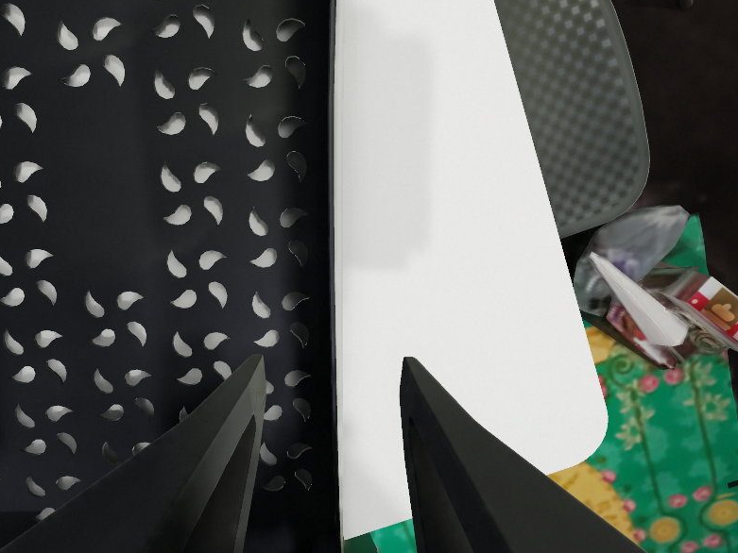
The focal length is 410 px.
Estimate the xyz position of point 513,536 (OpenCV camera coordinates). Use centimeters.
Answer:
(1.7, 3.1, 5.1)

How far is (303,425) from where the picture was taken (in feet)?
0.587

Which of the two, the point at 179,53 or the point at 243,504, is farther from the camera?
the point at 179,53

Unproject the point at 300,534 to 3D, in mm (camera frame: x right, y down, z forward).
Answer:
(-32, 117, 190)

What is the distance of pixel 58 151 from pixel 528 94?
0.403 metres

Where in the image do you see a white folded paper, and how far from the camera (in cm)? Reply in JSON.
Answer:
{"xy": [646, 321], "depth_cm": 80.8}

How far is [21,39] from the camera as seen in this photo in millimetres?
141

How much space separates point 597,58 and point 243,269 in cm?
42.2

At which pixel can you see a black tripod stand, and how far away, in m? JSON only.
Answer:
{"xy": [686, 2], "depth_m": 0.789}

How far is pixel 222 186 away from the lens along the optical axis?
15.6 cm

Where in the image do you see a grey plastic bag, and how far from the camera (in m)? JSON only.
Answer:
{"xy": [644, 244], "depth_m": 0.733}

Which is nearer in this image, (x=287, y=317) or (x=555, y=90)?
(x=287, y=317)

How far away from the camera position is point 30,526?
0.180 m

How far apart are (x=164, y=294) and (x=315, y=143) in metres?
0.086

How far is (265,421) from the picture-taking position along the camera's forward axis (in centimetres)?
17.7

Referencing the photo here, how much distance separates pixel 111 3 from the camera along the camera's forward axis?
0.141 m

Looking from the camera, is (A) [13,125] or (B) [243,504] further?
(A) [13,125]

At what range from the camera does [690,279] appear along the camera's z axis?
756 mm

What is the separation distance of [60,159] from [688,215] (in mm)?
864

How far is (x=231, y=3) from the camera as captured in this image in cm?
14.4
